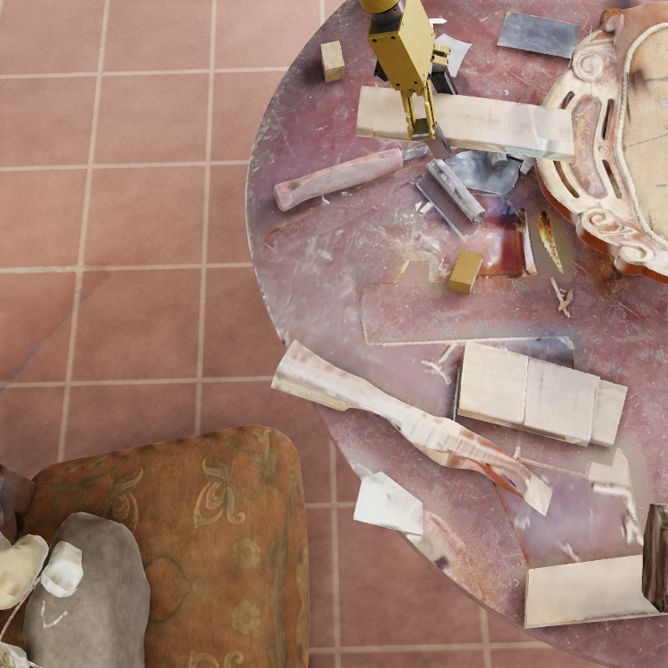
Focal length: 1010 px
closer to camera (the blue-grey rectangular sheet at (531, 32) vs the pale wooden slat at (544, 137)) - The pale wooden slat.
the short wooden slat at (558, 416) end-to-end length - 0.21 metres.
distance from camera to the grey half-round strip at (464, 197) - 1.41 metres.
